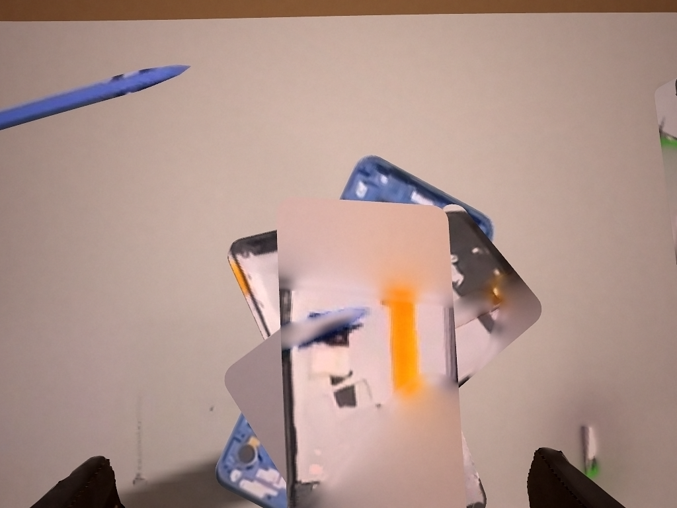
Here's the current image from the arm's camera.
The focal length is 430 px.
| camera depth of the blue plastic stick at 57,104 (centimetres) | 21.6 |
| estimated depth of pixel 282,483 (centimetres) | 20.1 |
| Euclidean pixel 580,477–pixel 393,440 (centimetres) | 11.8 |
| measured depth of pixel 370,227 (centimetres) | 19.7 |
